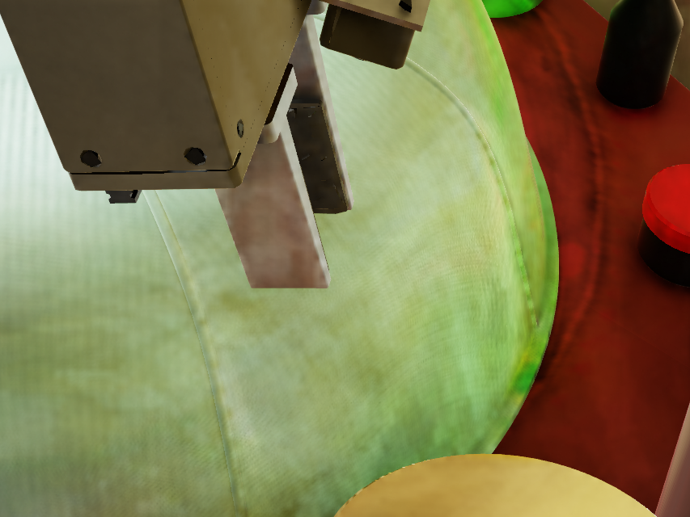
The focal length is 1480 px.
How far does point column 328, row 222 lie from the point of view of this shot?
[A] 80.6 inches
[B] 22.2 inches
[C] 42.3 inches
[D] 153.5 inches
B
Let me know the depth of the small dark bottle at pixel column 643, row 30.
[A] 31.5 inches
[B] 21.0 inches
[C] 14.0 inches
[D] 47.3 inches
A
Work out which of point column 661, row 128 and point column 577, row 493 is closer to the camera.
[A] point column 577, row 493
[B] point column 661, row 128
A
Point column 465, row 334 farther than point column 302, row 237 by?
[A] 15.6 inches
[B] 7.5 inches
B
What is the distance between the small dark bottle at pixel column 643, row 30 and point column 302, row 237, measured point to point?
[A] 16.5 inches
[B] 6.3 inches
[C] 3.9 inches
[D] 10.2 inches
A
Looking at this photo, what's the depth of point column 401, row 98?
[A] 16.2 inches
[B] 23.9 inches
B
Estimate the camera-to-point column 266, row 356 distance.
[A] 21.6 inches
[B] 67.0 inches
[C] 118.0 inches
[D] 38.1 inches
A
